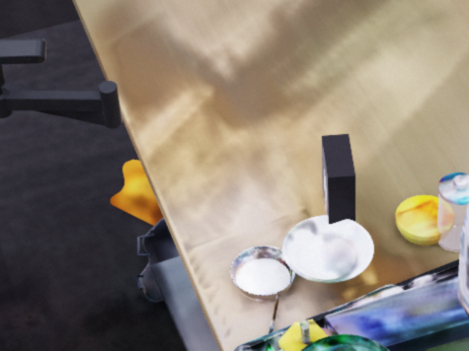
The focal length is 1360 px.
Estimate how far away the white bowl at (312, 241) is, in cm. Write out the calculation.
True size ≈ 14.6 cm
Edge pixels: (282, 248), (373, 248)
Size in the image = 373 − 282 = 91 px
Depth = focal length × true size / size in the image = 1360 × 14.6 / 91 = 218.2 cm
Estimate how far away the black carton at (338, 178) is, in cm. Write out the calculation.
True size ≈ 14.5 cm
Edge pixels: (338, 134), (338, 221)
Size in the image = 221 − 134 = 87 px
Depth = focal length × true size / size in the image = 1360 × 14.5 / 87 = 226.7 cm
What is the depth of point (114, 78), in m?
2.632
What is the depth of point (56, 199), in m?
3.346
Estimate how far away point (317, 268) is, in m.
2.195
